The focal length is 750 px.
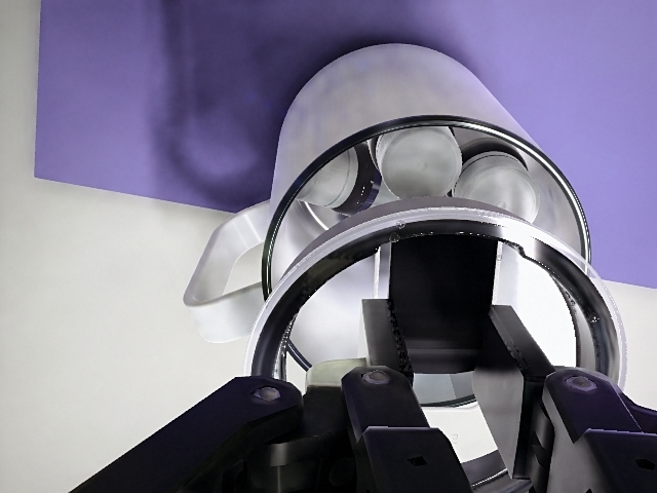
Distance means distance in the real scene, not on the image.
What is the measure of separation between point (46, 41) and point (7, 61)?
1.8cm

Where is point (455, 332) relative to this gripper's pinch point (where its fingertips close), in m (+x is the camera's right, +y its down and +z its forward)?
(0.004, -0.003, -0.005)

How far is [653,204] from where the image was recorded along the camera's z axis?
29.2 centimetres

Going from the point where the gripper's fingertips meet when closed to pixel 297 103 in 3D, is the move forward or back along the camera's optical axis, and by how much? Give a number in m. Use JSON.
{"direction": "forward", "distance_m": 0.084}

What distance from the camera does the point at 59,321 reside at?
0.313 m

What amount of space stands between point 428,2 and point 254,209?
0.094 m

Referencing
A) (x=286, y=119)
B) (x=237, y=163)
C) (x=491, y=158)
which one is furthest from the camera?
(x=237, y=163)

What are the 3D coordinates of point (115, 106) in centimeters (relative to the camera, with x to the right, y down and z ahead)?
(-7.7, -5.1, 27.2)

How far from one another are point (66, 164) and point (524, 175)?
17.2cm

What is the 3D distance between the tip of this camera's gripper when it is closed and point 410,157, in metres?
0.049

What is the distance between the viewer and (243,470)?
5.00 inches

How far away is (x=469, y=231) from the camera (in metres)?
0.151

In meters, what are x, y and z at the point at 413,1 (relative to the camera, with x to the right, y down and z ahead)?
(0.029, -0.084, 0.258)

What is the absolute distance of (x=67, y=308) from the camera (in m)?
0.310

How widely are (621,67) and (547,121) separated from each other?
3.1 cm

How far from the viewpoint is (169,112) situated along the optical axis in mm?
273

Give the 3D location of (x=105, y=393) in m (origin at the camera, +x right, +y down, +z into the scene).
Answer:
(-0.097, 0.064, 0.328)

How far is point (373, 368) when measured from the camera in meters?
0.129

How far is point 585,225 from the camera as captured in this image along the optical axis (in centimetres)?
18.6

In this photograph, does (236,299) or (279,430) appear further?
(236,299)

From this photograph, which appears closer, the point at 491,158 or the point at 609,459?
the point at 609,459

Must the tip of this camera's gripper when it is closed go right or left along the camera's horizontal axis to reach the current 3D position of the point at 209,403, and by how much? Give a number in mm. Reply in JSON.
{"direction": "left", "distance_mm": 42}

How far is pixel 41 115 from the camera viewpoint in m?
0.272

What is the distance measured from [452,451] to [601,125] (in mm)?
211

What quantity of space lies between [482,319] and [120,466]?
92 mm

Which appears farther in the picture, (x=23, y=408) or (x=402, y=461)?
(x=23, y=408)

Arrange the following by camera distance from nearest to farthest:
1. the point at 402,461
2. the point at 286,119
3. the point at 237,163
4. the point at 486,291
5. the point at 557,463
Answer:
the point at 402,461 < the point at 557,463 < the point at 486,291 < the point at 286,119 < the point at 237,163
